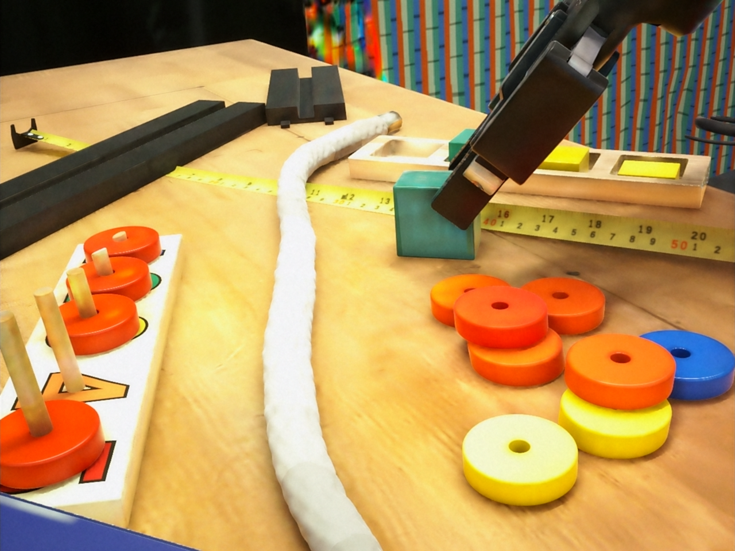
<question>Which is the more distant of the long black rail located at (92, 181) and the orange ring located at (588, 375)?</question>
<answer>Farther: the long black rail</answer>
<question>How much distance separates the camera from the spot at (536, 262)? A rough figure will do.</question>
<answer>Somewhere near 42 cm.</answer>
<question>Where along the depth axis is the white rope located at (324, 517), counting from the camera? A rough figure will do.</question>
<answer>24 cm.</answer>
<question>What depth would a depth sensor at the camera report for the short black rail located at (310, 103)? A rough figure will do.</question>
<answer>73 cm, roughly.</answer>
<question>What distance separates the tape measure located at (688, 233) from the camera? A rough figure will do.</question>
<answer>40 cm from the camera.</answer>
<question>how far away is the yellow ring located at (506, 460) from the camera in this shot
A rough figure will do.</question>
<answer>About 27 cm.</answer>
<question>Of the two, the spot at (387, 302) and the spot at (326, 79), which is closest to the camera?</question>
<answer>The closer one is the spot at (387, 302).</answer>
